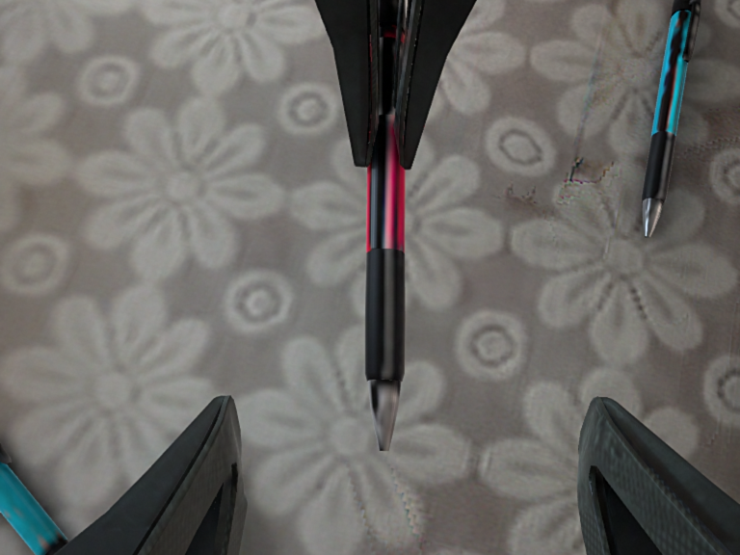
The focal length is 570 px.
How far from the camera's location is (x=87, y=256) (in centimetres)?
25.8

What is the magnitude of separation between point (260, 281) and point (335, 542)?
111mm

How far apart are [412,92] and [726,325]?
0.614 feet

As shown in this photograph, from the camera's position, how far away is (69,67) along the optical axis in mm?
288

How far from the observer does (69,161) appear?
0.273 meters

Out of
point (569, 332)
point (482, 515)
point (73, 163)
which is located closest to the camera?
point (482, 515)

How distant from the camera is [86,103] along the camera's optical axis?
0.925 ft

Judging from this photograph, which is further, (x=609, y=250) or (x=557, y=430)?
(x=609, y=250)

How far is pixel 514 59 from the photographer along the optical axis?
0.929 ft

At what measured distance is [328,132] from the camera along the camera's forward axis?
274 millimetres

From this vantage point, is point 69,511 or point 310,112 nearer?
point 69,511

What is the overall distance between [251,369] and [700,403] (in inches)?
7.28

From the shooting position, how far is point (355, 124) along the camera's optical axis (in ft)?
0.473

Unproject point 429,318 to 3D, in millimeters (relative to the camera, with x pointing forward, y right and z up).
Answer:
(246, 25, -18)

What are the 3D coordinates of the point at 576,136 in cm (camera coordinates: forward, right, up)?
(27.0, 9.7, 6.7)

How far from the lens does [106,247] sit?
0.851ft

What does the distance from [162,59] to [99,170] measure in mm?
66
